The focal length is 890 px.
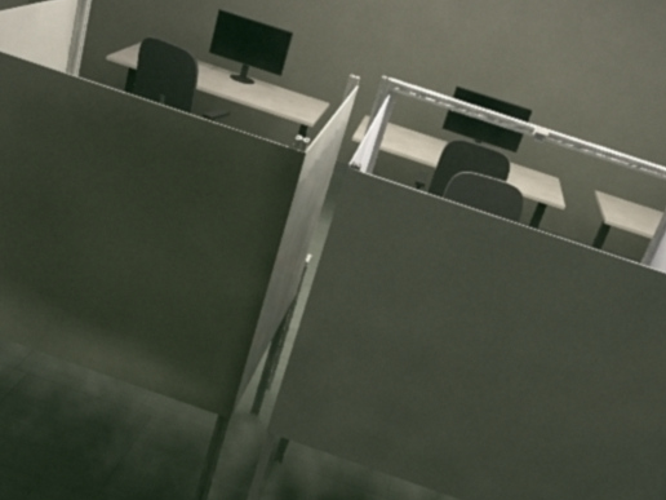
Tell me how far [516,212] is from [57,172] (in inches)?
116.53

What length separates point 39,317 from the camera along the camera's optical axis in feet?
9.979

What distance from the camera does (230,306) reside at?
9.507ft

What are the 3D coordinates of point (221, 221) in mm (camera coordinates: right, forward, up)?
(-351, 2793, 90)

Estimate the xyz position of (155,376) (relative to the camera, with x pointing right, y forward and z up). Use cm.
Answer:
(-60.6, 304.6, -43.1)

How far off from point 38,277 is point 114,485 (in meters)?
1.067

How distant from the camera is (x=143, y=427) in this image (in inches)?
157.06

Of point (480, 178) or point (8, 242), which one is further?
point (480, 178)

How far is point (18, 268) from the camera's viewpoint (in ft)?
9.794

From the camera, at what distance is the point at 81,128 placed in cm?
276.2

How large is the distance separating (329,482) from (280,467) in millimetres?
230

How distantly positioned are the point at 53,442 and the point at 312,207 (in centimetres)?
148.5

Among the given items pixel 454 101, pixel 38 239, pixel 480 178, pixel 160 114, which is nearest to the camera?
pixel 160 114

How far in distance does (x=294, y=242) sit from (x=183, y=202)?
1.805 ft

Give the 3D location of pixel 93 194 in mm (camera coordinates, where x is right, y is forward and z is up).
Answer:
(-765, 2837, 178)

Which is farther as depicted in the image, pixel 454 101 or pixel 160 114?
pixel 454 101

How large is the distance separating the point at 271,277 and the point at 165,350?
0.466 meters

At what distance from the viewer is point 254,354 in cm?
314.8

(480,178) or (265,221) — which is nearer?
(265,221)

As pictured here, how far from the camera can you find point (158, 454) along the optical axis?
3.854 meters

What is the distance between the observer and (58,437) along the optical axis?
377.3 cm

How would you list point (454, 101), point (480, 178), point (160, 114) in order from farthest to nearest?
1. point (480, 178)
2. point (454, 101)
3. point (160, 114)

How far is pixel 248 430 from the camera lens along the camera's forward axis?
13.700 feet
